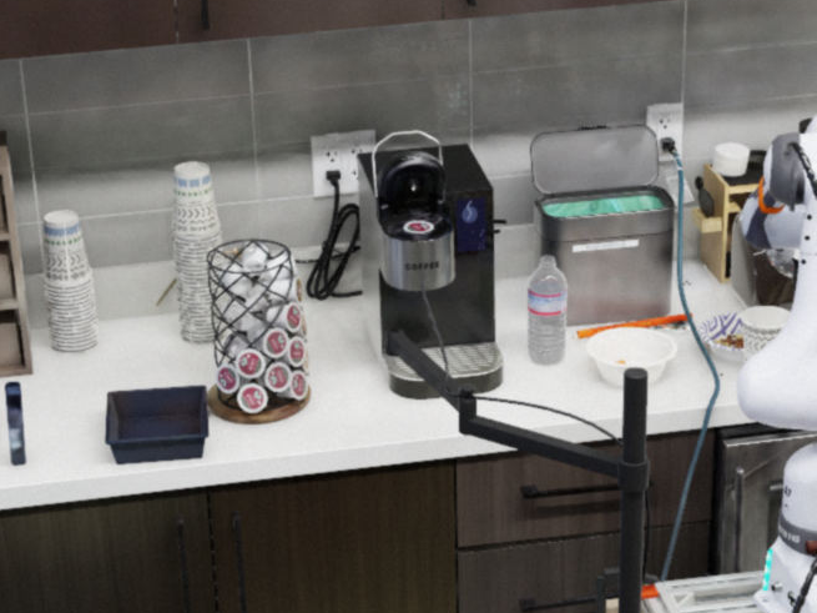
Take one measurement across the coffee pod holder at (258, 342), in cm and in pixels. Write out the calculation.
Real span ≈ 31.2 cm
Edge pixels: (258, 240), (258, 424)
Span in the image = 424 − 240 = 184 px
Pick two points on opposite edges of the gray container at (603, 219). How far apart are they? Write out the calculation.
Real span ≈ 36.1 cm
Edge pixels: (600, 125), (607, 323)
Span in the image = √((607 − 600)² + (323 − 125)²) = 198 px
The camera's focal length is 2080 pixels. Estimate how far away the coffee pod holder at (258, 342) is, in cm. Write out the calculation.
Depth = focal length × real span / span in the image = 2080 × 31.2 / 184 = 352.7 cm
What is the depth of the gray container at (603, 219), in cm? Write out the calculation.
Depth = focal length × real span / span in the image = 2080 × 36.1 / 198 = 379.2 cm
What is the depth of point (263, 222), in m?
3.872
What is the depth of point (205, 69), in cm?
372.2
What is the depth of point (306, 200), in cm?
386.5
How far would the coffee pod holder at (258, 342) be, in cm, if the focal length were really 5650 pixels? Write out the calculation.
Depth = focal length × real span / span in the image = 5650 × 31.2 / 184 = 958.0 cm
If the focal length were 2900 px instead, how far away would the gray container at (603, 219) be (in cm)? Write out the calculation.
Depth = focal length × real span / span in the image = 2900 × 36.1 / 198 = 528.7 cm
